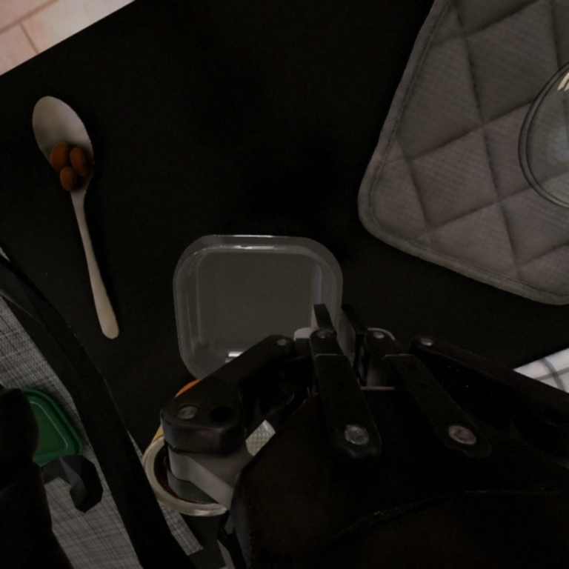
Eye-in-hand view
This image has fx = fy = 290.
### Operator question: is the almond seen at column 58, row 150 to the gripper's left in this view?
Yes

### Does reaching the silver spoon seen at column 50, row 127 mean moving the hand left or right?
Left

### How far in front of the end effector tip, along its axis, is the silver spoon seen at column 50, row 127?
About 6.2 cm

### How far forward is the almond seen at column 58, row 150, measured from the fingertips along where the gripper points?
About 5.9 cm

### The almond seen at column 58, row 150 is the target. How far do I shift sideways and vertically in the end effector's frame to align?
Left: 17.6 cm and up: 9.8 cm

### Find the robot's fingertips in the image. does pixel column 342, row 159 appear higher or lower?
Higher

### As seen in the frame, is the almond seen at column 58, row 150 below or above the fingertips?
Above

